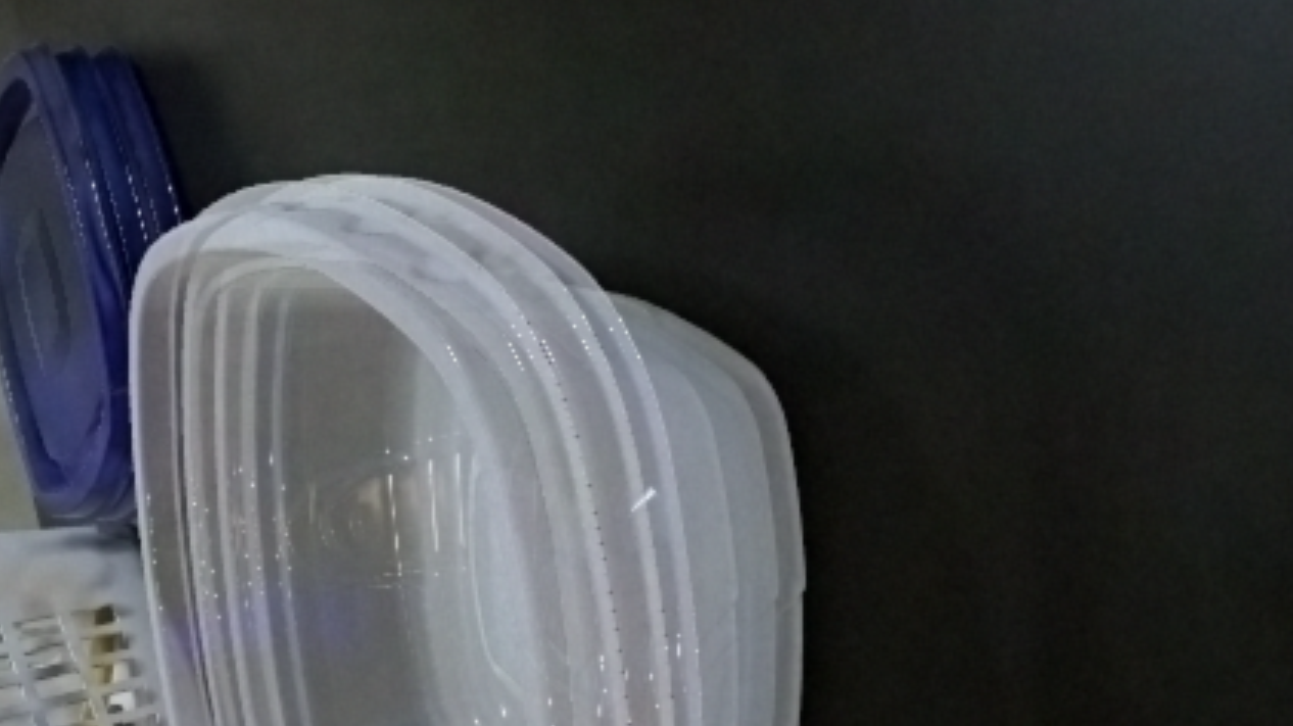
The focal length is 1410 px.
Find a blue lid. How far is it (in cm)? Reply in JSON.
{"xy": [22, 222], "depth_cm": 57.0}
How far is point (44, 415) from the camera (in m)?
0.590
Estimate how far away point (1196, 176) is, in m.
0.192
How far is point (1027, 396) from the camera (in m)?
0.220
